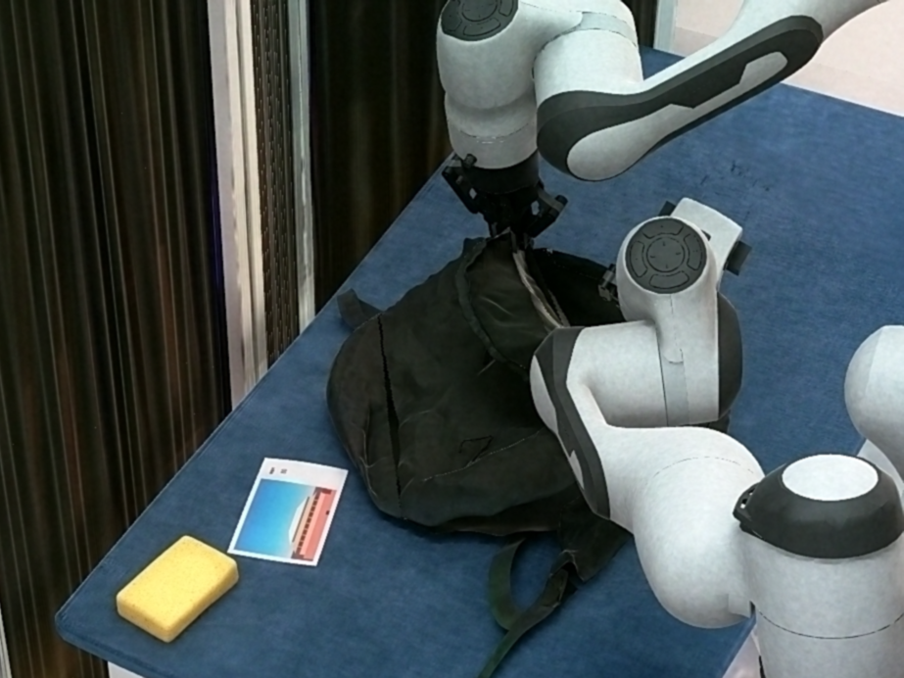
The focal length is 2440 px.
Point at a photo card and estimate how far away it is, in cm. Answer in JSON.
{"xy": [276, 525], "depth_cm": 243.5}
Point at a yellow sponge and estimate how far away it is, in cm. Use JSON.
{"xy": [197, 588], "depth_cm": 233.9}
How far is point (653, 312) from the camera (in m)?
2.088
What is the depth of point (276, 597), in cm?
236.6
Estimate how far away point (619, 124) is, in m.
2.100
